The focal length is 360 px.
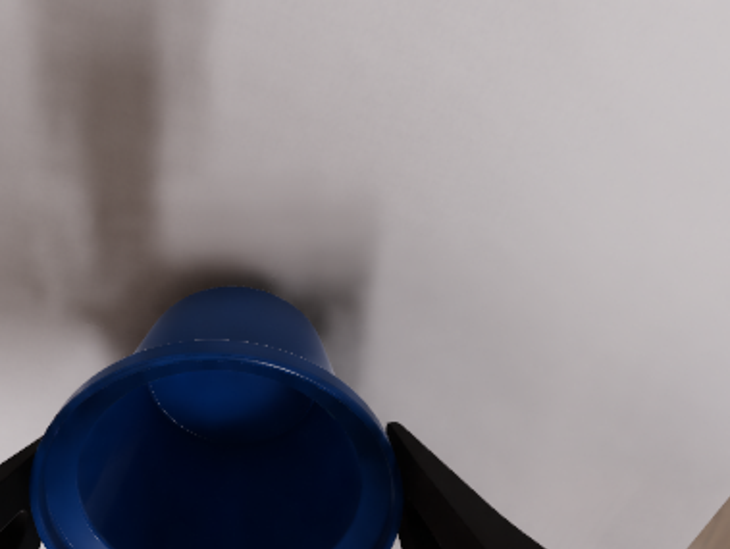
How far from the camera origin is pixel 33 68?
7.1cm

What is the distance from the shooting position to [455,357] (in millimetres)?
149

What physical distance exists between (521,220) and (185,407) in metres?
0.126

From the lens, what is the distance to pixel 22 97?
0.073 meters

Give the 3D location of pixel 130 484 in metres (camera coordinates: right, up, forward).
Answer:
(-0.067, -0.057, 0.100)

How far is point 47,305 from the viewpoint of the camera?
102mm

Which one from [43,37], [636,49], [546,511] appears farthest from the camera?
[546,511]

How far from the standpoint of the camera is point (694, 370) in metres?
0.175

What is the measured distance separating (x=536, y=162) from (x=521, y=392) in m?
0.084

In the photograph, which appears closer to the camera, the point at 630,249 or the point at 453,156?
the point at 453,156

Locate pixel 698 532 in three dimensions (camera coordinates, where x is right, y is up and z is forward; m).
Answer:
(0.122, -0.096, 0.215)

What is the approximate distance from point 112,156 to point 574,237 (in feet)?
0.485

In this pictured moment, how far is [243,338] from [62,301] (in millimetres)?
74

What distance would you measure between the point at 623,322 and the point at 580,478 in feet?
0.224

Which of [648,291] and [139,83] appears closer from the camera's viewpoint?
[139,83]

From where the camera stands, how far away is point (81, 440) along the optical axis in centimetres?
7.4

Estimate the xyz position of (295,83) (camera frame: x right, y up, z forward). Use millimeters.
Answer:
(-21, 55, 94)

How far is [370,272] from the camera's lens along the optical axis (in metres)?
0.127

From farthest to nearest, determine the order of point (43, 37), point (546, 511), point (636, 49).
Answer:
point (546, 511) → point (636, 49) → point (43, 37)

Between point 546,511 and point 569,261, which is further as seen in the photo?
point 546,511

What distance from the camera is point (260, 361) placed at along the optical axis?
7.1 centimetres

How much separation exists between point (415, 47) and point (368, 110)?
0.069 ft

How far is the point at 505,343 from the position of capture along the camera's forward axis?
152mm
